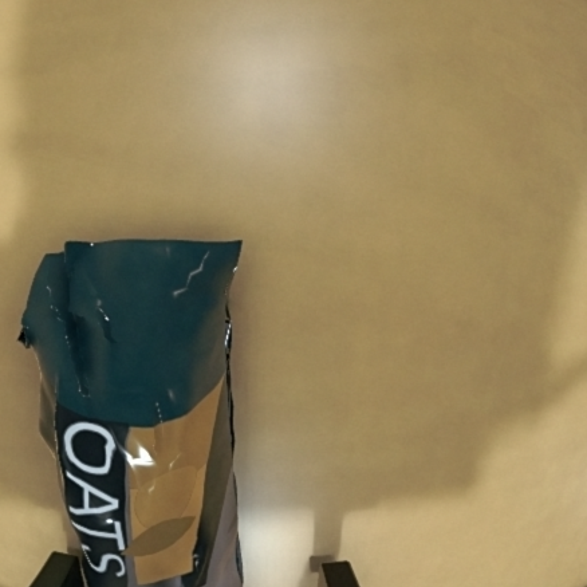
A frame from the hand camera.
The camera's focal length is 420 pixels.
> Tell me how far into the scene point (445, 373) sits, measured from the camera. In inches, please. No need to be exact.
4 in.
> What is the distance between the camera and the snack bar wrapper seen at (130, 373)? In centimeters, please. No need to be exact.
6 cm.
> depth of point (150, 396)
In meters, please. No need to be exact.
0.07 m.
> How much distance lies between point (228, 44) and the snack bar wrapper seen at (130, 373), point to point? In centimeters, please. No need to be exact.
8 cm.
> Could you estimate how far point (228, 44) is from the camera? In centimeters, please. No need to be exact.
9 cm.
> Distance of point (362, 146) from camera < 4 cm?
No.
